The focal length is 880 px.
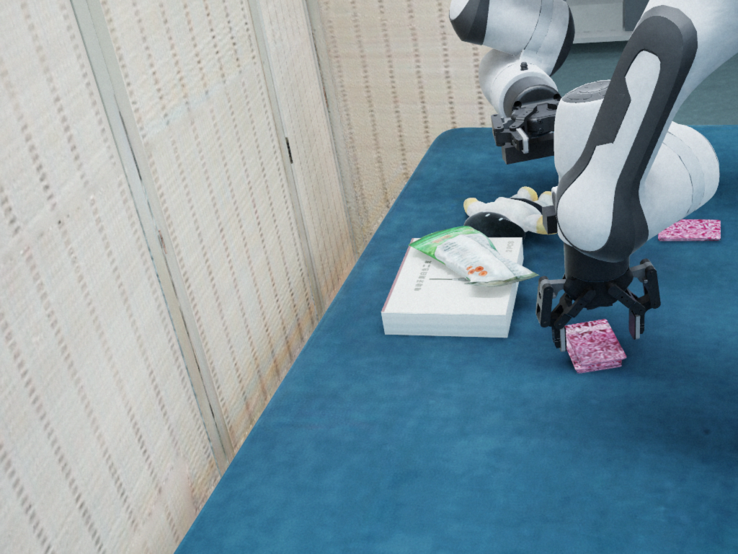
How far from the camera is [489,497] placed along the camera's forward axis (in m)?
0.95

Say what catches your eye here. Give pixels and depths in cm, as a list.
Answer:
- pink marbled block (586, 340): 114.1 cm

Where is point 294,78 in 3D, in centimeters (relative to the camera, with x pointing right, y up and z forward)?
(-13.9, 37.1, 164.3)

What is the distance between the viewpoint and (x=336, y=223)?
195.4cm

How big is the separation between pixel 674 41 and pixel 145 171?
0.61 meters

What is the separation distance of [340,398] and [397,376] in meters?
0.08

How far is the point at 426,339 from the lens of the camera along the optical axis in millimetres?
1212

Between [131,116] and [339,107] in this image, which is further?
[339,107]

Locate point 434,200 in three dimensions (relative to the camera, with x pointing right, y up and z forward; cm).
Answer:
(11.7, 13.4, 155.6)

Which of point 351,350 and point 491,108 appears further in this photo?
point 491,108

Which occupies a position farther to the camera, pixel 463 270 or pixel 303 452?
pixel 463 270

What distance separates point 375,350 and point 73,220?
46.8 centimetres

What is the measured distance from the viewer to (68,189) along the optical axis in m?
0.89

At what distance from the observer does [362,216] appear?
2122 mm

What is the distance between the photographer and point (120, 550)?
3.154 ft

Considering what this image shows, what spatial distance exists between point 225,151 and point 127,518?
0.53 m

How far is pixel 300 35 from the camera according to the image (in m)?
1.76

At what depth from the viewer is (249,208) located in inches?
52.79
